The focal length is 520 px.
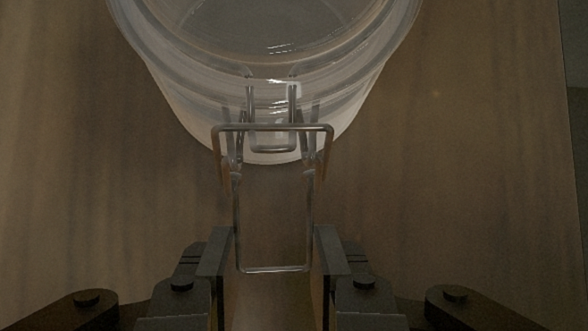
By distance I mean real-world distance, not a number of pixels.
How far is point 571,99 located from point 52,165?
118.9 cm

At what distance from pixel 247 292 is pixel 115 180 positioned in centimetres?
6.4

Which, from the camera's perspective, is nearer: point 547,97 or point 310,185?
point 310,185

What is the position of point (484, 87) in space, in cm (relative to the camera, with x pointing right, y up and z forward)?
(7.6, 3.1, 20.7)

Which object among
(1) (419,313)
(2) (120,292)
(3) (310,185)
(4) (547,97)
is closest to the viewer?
(1) (419,313)

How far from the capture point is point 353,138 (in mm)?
201

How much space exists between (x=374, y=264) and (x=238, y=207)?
72 mm

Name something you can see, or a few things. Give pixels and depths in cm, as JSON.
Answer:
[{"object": "clear jar", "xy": [328, 24], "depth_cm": 11.3}]

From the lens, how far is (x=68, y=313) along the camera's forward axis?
0.101m

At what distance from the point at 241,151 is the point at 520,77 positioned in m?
0.136

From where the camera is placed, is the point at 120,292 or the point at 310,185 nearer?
the point at 310,185

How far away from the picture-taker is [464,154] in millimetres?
202

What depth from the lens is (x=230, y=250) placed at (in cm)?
13.4

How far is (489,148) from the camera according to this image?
7.98 inches

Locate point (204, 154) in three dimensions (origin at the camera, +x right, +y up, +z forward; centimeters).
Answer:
(-3.4, 0.4, 19.7)

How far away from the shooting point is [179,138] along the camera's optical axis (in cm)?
19.7

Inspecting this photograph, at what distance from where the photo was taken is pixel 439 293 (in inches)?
4.29

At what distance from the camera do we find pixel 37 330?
9.5cm
